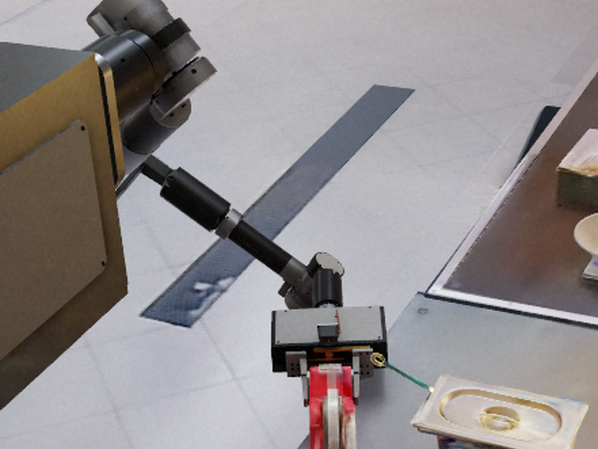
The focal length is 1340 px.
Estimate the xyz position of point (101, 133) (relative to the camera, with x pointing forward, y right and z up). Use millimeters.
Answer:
(1371, -203, 93)

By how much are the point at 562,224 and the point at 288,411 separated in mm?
1140

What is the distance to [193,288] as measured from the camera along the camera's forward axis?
363.9cm

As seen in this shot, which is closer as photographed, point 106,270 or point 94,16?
point 106,270

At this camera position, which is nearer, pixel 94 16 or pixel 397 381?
pixel 94 16

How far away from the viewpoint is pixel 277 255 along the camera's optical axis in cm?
195.3

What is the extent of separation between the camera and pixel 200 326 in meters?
3.473

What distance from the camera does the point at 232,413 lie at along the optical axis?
10.264 feet

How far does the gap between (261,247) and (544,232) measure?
0.485 m

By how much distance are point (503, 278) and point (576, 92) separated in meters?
0.726

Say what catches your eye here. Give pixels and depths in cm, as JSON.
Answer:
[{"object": "red tape dispenser", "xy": [334, 402], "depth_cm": 159.5}, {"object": "carton", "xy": [586, 181], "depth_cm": 218.1}]

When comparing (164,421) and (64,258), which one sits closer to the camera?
(64,258)

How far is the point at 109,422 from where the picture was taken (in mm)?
3124

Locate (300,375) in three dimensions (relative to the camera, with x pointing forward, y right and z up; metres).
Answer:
(1.767, 0.002, -0.198)

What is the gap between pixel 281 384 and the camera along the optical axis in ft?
10.558

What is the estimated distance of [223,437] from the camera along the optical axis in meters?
3.048

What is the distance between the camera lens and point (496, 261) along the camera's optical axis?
207.4 centimetres

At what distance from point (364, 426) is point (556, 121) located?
989mm
